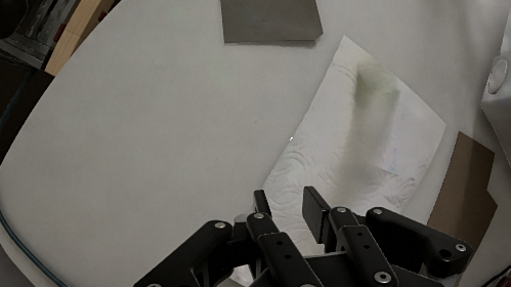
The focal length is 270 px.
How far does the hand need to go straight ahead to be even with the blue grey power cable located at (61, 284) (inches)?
2.1 inches.
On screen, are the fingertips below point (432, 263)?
Nope.
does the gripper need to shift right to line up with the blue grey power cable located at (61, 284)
Nope.
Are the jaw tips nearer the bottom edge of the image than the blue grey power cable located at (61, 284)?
Nope.
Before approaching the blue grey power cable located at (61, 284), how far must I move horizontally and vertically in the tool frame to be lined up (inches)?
9.3 inches left / 5.9 inches down.
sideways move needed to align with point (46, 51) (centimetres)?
25.4 centimetres left.
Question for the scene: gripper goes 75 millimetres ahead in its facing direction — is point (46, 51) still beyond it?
Yep.
